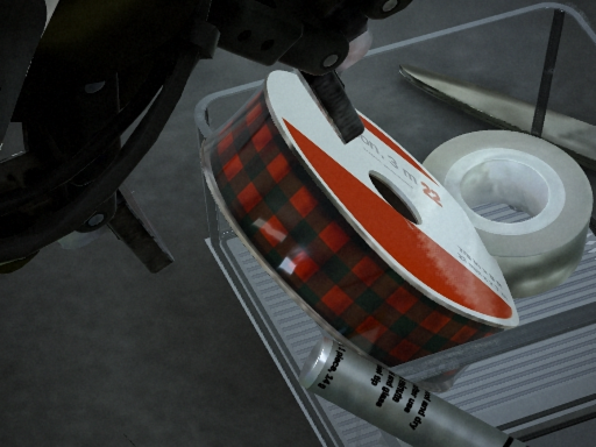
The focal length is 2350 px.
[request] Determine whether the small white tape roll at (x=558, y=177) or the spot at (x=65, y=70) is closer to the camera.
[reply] The spot at (x=65, y=70) is nearer the lens.
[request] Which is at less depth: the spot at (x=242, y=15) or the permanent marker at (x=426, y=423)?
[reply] That's the spot at (x=242, y=15).
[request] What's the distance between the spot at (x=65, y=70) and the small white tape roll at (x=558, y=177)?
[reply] Roughly 285 mm in a straight line.
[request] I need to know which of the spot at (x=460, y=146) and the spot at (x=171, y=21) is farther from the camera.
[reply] The spot at (x=460, y=146) is further away.
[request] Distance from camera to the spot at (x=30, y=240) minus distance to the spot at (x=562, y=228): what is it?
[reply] Roughly -240 mm.
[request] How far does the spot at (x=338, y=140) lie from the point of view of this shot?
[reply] I'd say 655 mm.
